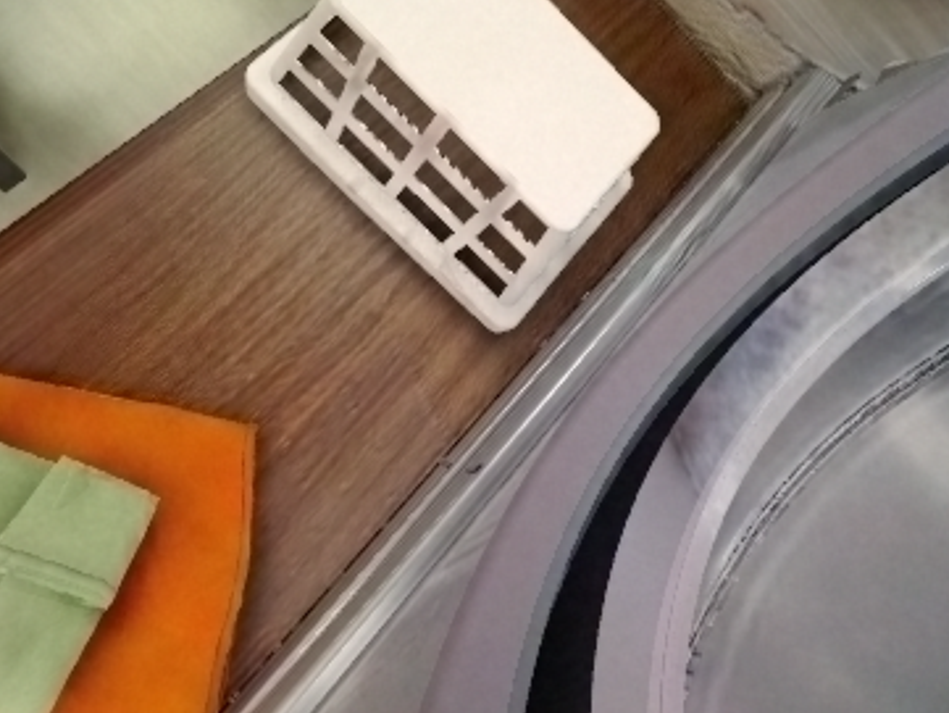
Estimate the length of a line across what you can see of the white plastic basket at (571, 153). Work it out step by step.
True size ≈ 9.9 cm
Opposite edges: (365, 212), (562, 15)
Apparent size = √((562 − 365)² + (212 − 15)²) = 279 px
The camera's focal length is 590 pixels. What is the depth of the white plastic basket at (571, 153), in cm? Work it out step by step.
Distance = focal length × true size ÷ apparent size = 590 × 9.9 ÷ 279 = 20.9 cm
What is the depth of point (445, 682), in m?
0.093
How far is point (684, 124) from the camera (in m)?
0.290
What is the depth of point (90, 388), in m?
0.205
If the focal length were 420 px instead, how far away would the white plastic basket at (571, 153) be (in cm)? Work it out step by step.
Distance = focal length × true size ÷ apparent size = 420 × 9.9 ÷ 279 = 14.9 cm
